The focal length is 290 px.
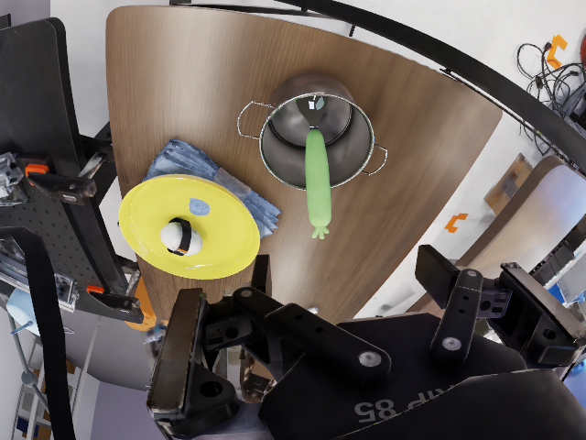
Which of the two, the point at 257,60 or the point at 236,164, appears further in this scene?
the point at 236,164

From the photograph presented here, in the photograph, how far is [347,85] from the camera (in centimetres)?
25.8

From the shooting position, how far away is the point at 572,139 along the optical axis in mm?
196

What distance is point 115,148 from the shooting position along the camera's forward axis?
29.1cm

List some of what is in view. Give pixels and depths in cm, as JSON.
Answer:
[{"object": "yellow plate", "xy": [226, 234], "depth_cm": 36.0}, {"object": "spoon", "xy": [315, 185], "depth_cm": 24.3}]

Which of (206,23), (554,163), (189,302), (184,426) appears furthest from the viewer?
(206,23)

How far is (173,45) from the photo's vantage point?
21.8 cm

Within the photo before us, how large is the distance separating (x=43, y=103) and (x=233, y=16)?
0.216 meters

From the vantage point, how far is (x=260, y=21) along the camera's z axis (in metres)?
0.210

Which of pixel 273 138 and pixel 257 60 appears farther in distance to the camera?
pixel 273 138

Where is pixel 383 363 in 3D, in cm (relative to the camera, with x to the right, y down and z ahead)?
(2.3, 3.7, 6.5)

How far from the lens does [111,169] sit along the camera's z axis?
488 millimetres

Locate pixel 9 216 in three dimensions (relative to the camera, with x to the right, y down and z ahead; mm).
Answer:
(-444, -5, 296)

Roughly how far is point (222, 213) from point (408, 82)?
253 millimetres

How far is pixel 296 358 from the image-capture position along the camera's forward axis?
0.308 ft

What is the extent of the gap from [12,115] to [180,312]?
34.0 centimetres

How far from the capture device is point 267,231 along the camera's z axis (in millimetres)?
362

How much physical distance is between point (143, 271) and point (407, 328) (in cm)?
49.3
